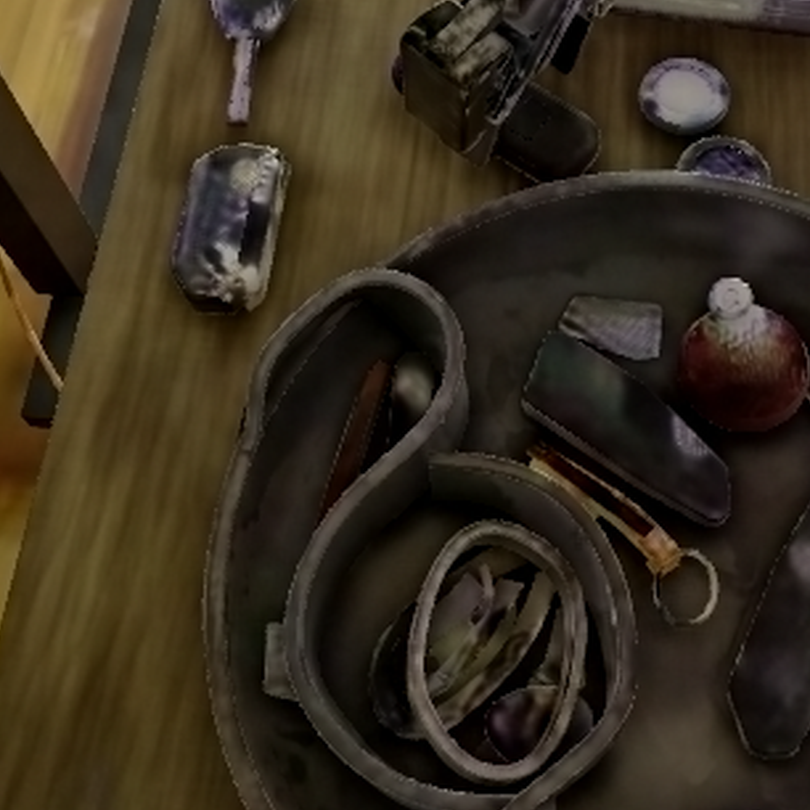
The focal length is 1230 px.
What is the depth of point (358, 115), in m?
0.504
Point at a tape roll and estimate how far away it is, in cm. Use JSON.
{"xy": [467, 538], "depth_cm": 38.9}
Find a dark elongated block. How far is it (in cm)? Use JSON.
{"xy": [660, 451], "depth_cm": 42.0}
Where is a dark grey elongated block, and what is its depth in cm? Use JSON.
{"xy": [787, 652], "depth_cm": 39.3}
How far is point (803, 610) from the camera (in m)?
0.398
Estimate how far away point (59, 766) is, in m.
0.390
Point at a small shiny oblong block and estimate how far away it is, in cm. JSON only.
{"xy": [247, 197], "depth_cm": 46.6}
